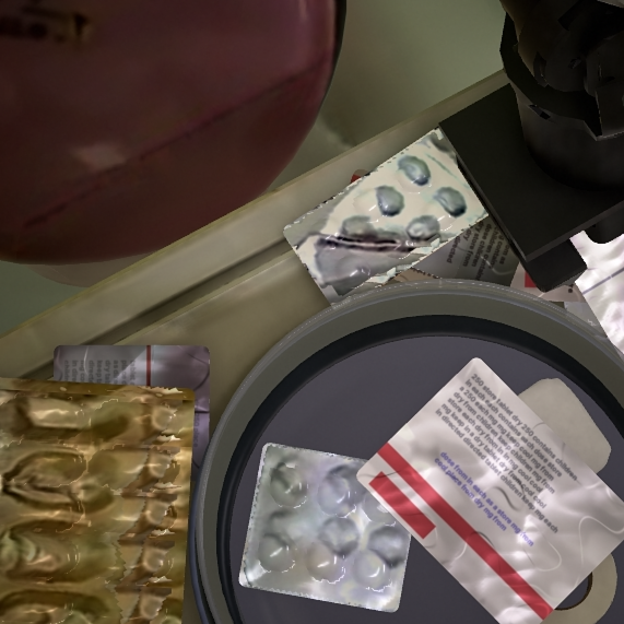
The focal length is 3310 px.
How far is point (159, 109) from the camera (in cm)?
184.1
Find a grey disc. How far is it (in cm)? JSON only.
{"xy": [293, 386], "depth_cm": 132.0}
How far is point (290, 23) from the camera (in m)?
1.856
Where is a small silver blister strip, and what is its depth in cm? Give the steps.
Position in the image: (321, 530)
Edges: (251, 513), (409, 541)
Apparent size = sqrt((409 - 251)^2 + (541 - 513)^2) = 160 px
Real size ≈ 6.4 cm
Distance = focal length * real size / apparent size = 3310 * 6.4 / 160 = 132.4 cm
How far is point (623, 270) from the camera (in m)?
1.320
